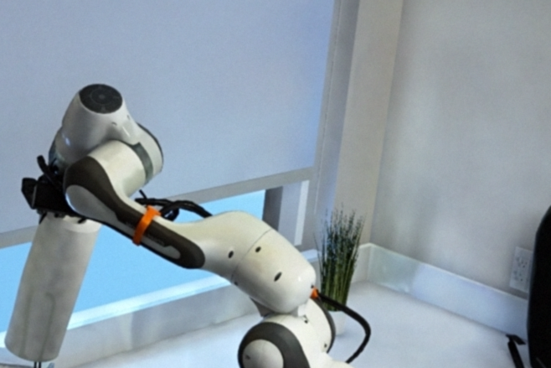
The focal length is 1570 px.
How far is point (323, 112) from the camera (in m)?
4.30
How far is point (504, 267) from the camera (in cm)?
422.9
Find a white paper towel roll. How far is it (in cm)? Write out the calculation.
Pixel: (33, 312)
Opposite edges: (21, 277), (77, 296)
Span in pixels = √((77 - 21)² + (296 - 277)²) = 59 px
Physical span ≈ 10.7 cm
Distance = focal length × physical span / span in pixels = 1570 × 10.7 / 59 = 284.7 cm
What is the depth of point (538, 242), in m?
3.93
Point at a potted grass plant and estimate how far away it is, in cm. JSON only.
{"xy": [333, 284], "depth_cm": 402.5}
